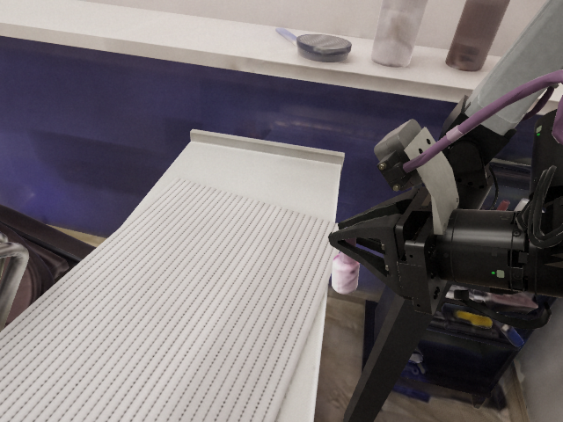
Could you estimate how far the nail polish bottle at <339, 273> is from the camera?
about 13.9 inches

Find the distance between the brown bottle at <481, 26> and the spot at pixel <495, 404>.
about 42.4 inches

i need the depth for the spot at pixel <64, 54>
about 40.7 inches

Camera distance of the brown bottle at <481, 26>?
about 24.3 inches

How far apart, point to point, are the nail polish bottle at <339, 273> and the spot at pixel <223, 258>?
about 6.8 inches

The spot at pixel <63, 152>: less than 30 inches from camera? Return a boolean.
false

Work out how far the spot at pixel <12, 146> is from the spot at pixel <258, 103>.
about 38.1 inches

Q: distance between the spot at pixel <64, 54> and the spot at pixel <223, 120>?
about 19.4 inches

